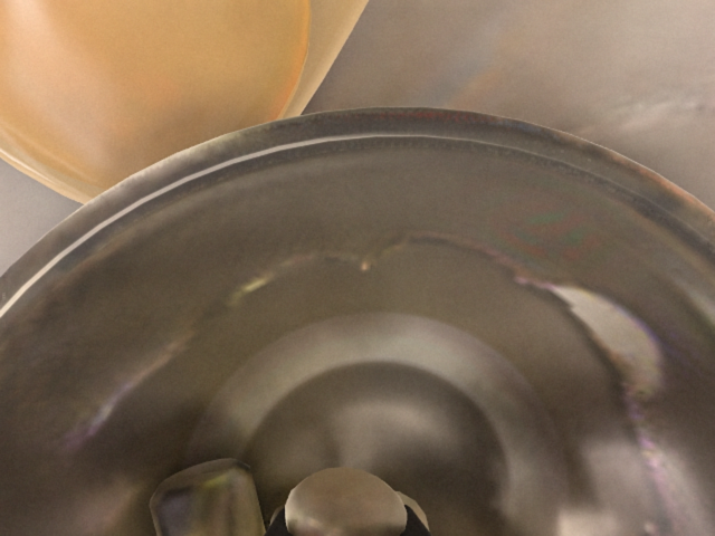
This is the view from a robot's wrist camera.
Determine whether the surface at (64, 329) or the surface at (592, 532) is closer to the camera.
the surface at (64, 329)
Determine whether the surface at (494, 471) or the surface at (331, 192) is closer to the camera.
the surface at (331, 192)
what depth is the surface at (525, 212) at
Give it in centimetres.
8.8 cm
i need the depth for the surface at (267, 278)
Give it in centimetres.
10.4 cm
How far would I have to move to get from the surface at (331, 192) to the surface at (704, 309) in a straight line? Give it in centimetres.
5.8 cm
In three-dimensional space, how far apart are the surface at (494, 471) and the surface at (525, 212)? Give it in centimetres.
6.7 cm
